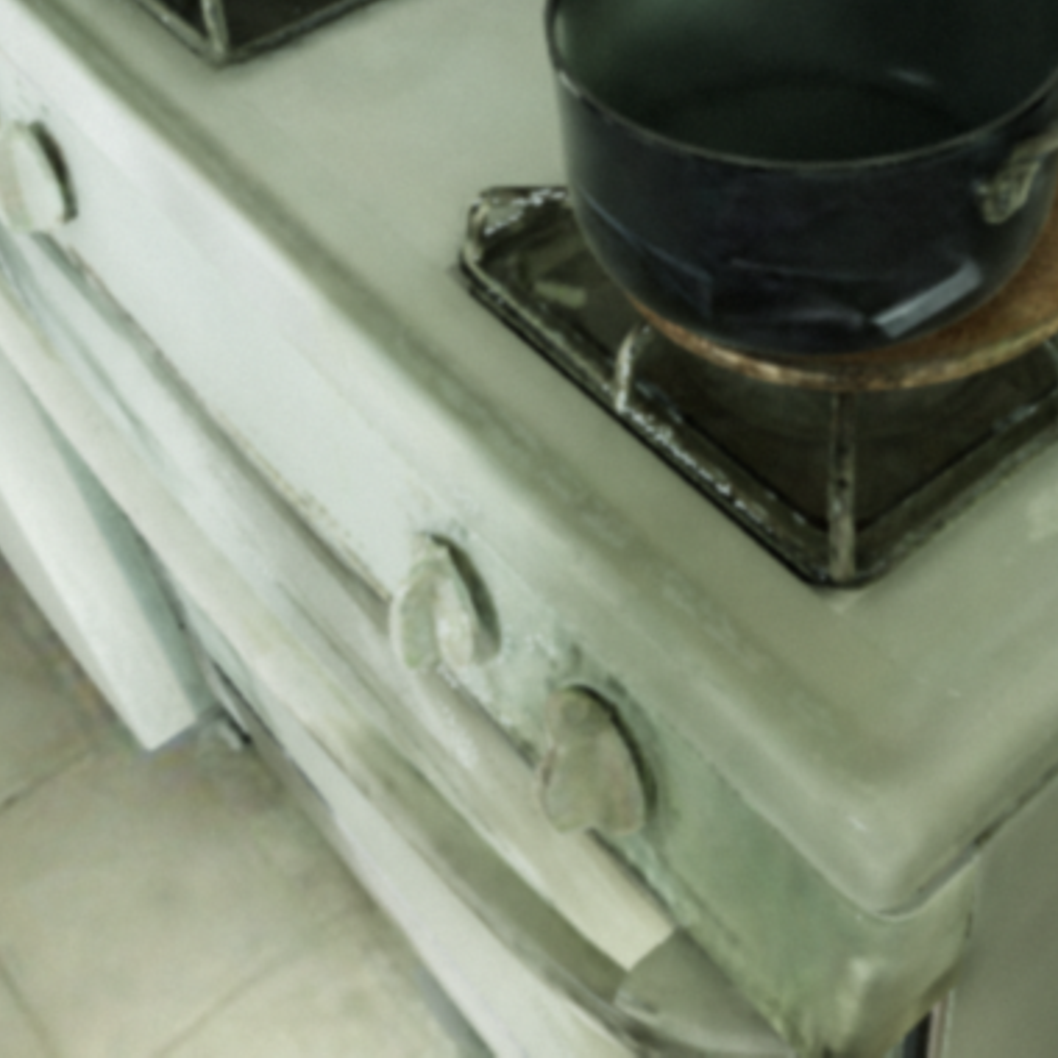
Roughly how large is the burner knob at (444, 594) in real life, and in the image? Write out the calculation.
Real size ≈ 5.0 cm
Edge pixels: (444, 534), (444, 665)
Size in the image = 665 - 534 = 131 px
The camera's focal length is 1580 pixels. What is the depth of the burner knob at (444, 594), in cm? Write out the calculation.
Distance from the camera = focal length * real size / size in the image = 1580 * 5.0 / 131 = 60.3 cm
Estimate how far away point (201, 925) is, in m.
1.383
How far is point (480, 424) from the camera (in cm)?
53.5
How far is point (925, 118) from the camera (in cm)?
57.2
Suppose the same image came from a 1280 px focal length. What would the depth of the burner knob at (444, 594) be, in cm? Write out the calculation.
Distance from the camera = focal length * real size / size in the image = 1280 * 5.0 / 131 = 48.9 cm
